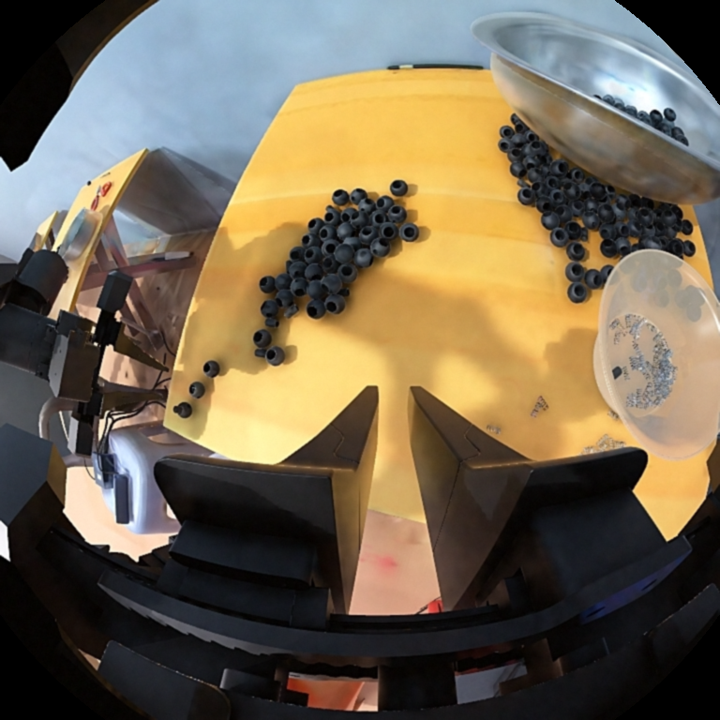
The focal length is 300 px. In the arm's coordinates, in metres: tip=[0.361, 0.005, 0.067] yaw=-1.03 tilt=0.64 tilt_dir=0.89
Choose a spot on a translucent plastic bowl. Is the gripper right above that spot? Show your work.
Translucent plastic bowl: pixel (675, 311)
Where the gripper would land: (421, 407)
Offset right in the picture ≈ 0.226 m
Offset up in the picture ≈ 0.064 m
Picture right, in the arm's axes = (cos(yaw), sin(yaw)) = (cos(-1.03), sin(-1.03)) = (0.515, -0.857)
Picture up, in the arm's axes = (-sin(yaw), cos(yaw)) = (0.857, 0.515)
Move = offset right × picture right + offset up × picture up = 0.226 × (0.515, -0.857) + 0.064 × (0.857, 0.515) = (0.171, -0.161) m
Target = tip + move = (0.361, 0.005) + (0.171, -0.161) = (0.532, -0.156) m
Length of the move = √(0.171² + (-0.161)²) = 0.235 m
Lined up (within 0.02 m)? 0.235 ≥ 0.02, so no
